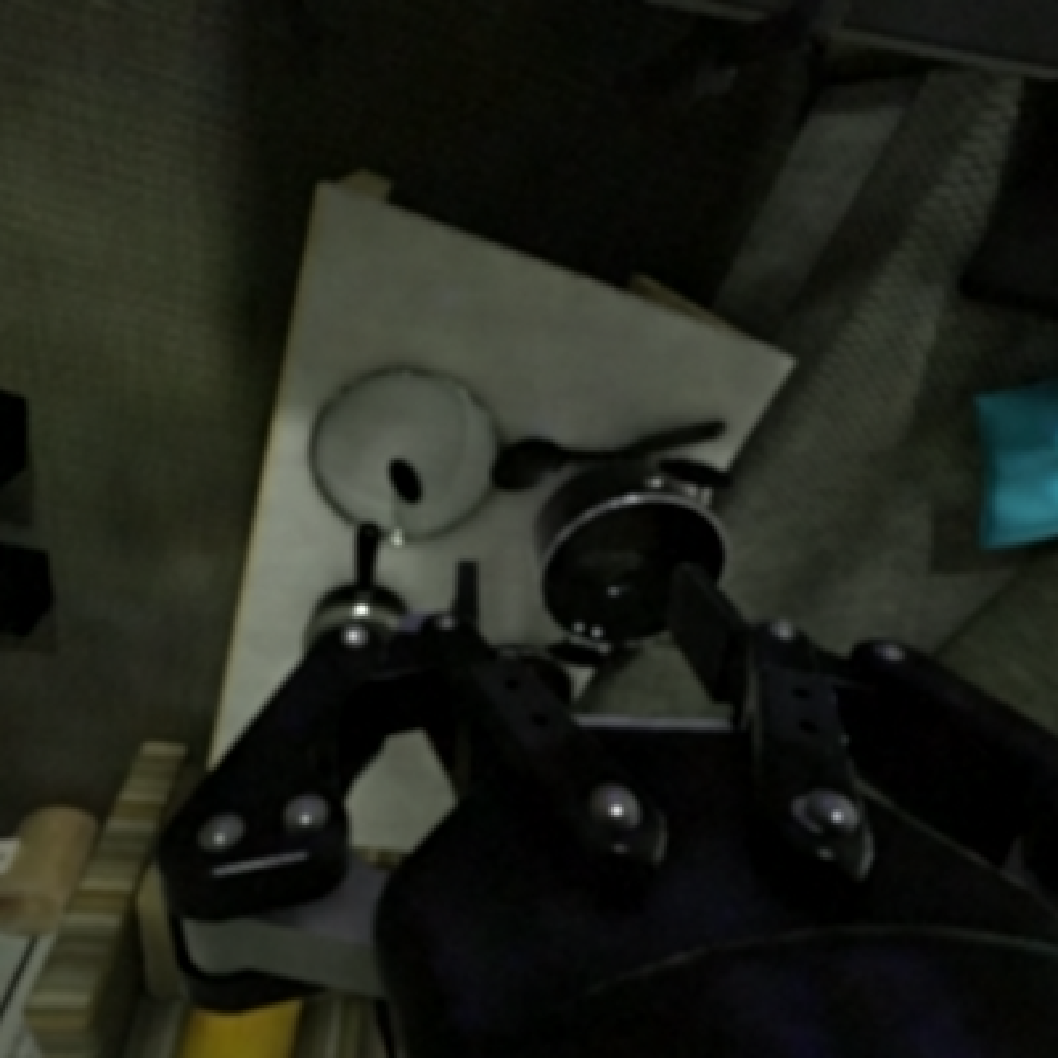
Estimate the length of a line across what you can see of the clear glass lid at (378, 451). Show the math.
Actual size ≈ 21.0 cm
Opposite edges: (310, 441), (488, 467)
Size in the image = √((488 - 310)² + (467 - 441)²) = 180 px
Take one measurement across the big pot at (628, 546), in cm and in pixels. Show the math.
Actual size ≈ 23.4 cm
Opposite edges: (534, 568), (726, 558)
Size in the image = √((726 - 534)² + (568 - 558)²) = 192 px
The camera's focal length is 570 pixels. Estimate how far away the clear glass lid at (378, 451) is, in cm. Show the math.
Depth = focal length × actual size / size in the image = 570 × 21.0 / 180 = 66.5 cm
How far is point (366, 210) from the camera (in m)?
0.544
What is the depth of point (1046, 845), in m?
0.077
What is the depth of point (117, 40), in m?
0.802
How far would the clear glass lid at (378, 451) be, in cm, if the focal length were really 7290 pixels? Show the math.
Depth = focal length × actual size / size in the image = 7290 × 21.0 / 180 = 850.5 cm
